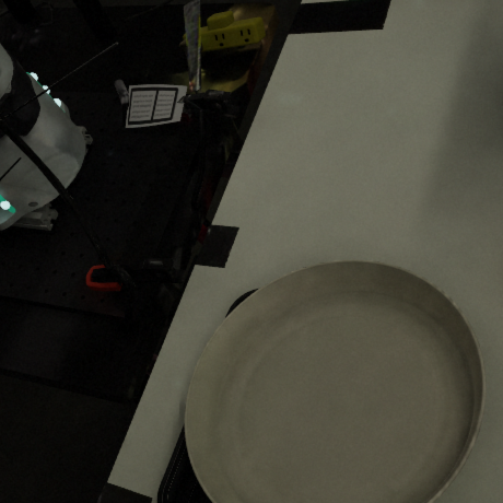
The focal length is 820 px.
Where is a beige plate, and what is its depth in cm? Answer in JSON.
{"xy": [348, 364], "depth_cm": 69.4}
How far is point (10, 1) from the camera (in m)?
1.199
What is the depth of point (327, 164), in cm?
85.5
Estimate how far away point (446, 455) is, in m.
0.611
